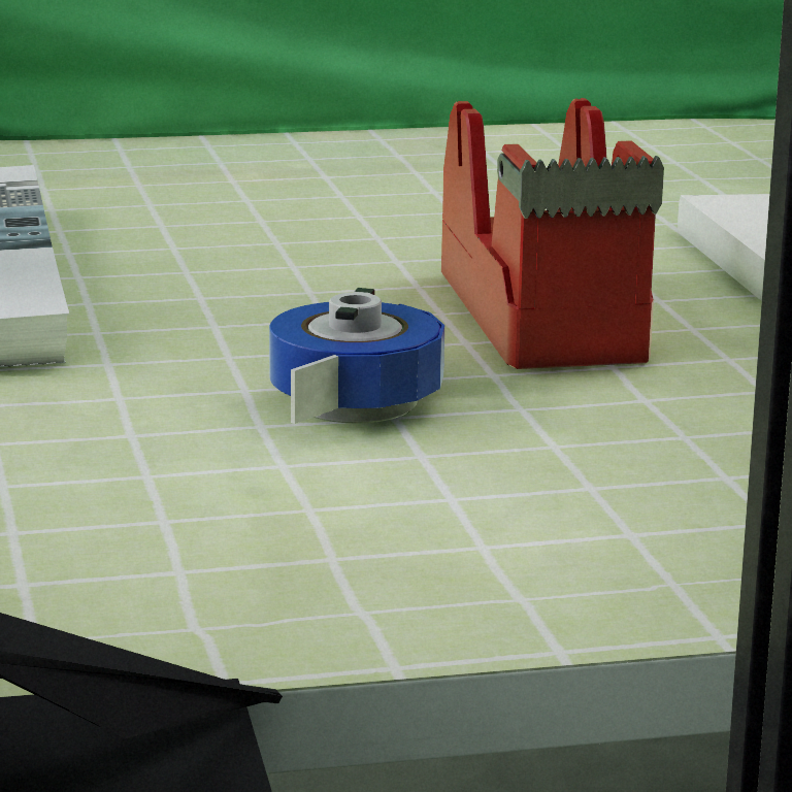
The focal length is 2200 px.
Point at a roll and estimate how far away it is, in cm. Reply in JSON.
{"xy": [300, 376], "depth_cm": 75.6}
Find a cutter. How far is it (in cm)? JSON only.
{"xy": [573, 191], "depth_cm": 82.4}
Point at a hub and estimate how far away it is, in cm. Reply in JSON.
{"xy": [364, 306], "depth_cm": 78.9}
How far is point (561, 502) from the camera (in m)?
0.724
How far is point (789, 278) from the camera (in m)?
0.481
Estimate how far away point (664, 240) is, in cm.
102.6
